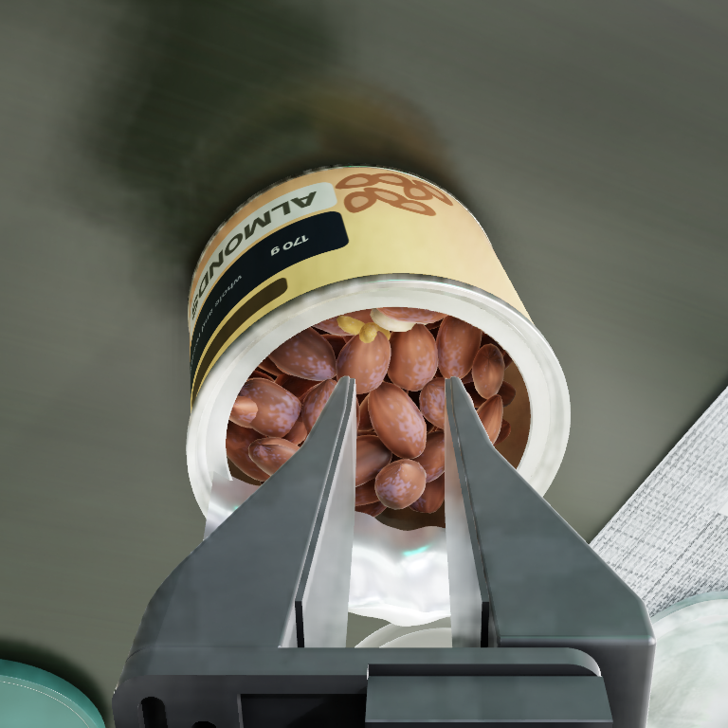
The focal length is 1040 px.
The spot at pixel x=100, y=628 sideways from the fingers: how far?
With respect to the gripper tips, the lateral displacement of the spot at pixel x=100, y=628 is 97 millimeters to the left.
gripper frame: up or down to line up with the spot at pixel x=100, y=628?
In the end effector's frame, pointing straight at the spot at pixel x=100, y=628 requires the gripper to move down.
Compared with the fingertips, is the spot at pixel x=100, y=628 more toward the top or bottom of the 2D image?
The spot at pixel x=100, y=628 is nearer the bottom of the 2D image than the fingertips.
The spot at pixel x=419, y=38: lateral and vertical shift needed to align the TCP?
The gripper is lined up with the spot at pixel x=419, y=38 once it moves 4 millimeters to the right and 60 millimeters up.
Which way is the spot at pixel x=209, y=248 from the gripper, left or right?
Relative to my fingers, the spot at pixel x=209, y=248 is on my left.
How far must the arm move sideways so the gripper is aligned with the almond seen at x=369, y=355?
I need to move sideways to line up with the almond seen at x=369, y=355, and the move is 8 millimeters to the left.
